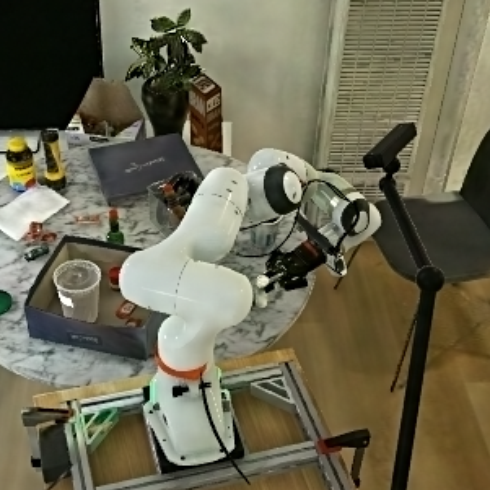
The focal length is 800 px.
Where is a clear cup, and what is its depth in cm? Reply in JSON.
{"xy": [70, 277], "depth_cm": 202.3}
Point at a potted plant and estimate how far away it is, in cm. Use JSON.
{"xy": [170, 85], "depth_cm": 266.7}
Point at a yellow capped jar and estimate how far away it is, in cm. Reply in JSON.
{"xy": [23, 161], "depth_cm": 240.4}
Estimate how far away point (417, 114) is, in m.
3.055
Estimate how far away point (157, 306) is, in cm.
148.0
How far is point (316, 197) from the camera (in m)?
2.052
